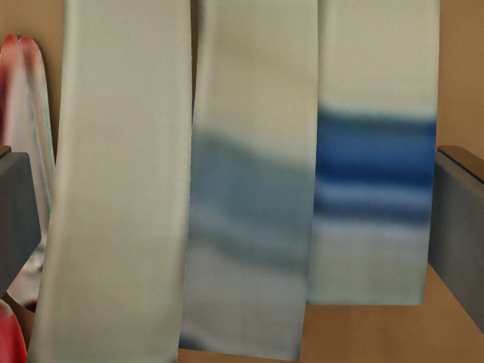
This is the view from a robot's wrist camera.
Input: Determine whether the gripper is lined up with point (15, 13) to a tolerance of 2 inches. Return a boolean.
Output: False
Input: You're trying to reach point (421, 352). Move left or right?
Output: Point (421, 352)? right.
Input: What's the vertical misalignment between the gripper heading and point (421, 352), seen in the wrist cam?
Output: Move 3 inches down.
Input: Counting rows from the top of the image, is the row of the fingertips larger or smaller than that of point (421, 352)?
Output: The row number is smaller for the fingertips.
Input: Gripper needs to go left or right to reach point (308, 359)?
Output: right
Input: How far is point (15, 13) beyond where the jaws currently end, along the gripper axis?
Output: Still 3 inches.
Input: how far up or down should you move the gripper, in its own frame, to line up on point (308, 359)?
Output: 3 inches down in the tool frame.
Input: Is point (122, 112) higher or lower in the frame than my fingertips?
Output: In the frame, point (122, 112) appears higher than the fingertips.
